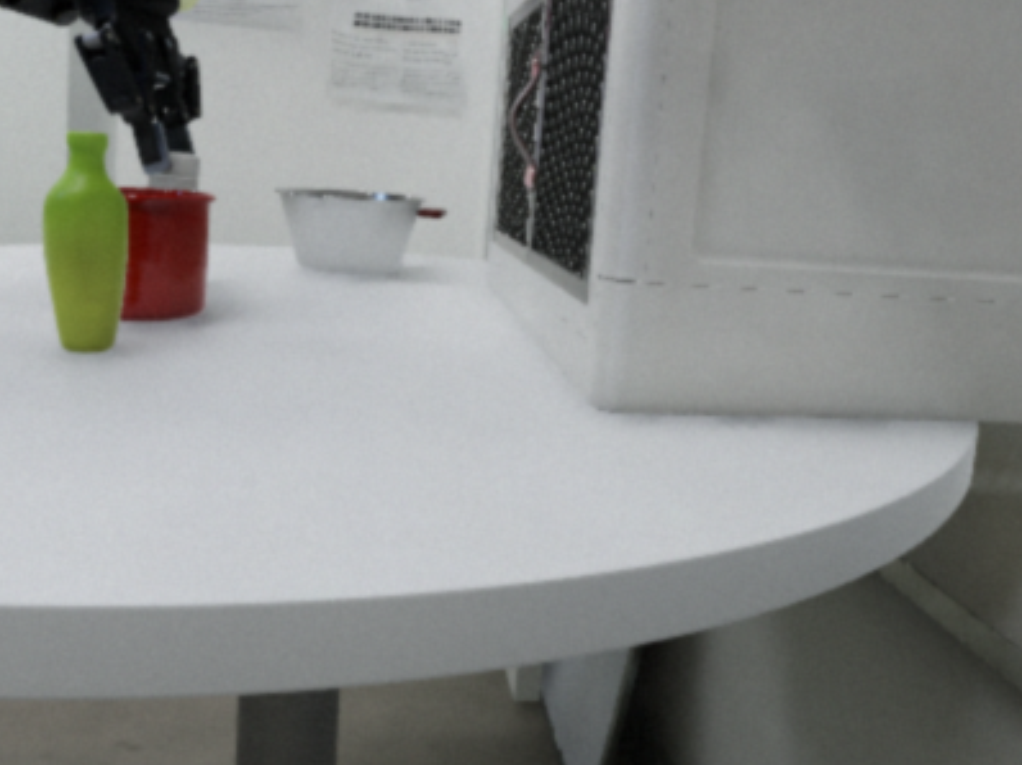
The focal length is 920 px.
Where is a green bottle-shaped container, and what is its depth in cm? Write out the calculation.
Location: (73, 245)
Edge pixels: (84, 131), (84, 353)
Span in the image = 353 - 131 = 222 px
Actual span ≈ 12.0 cm
Depth = focal length × actual span / span in the image = 920 × 12.0 / 222 = 49.7 cm
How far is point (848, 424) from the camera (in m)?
0.469
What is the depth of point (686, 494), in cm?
34.9
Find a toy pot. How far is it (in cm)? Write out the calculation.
Location: (319, 222)
Edge pixels: (357, 274), (361, 192)
Span in the image = √((361 - 357)² + (274 - 192)²) = 82 px
Actual span ≈ 8.4 cm
Depth = focal length × actual span / span in the image = 920 × 8.4 / 82 = 94.2 cm
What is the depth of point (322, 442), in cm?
37.9
